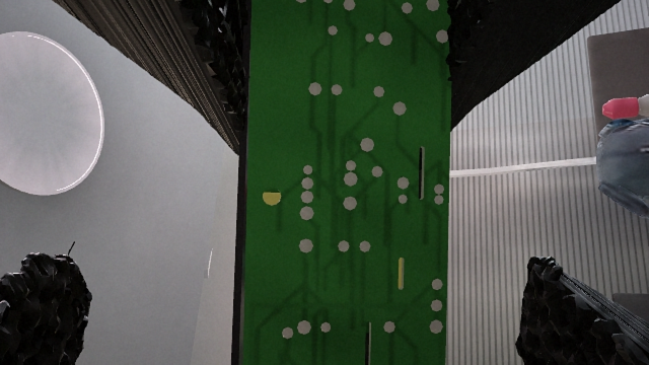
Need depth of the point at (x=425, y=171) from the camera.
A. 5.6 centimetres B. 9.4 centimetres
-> B
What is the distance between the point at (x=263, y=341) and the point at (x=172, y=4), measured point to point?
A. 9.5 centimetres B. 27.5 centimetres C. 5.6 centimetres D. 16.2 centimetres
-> C
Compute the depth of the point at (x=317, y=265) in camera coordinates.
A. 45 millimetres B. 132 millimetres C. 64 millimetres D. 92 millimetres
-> D
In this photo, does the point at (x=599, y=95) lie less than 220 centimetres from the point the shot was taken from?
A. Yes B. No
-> A
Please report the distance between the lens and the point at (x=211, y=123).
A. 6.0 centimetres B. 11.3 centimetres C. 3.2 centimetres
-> B
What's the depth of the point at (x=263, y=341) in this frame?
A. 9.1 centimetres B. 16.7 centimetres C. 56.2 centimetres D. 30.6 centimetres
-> A
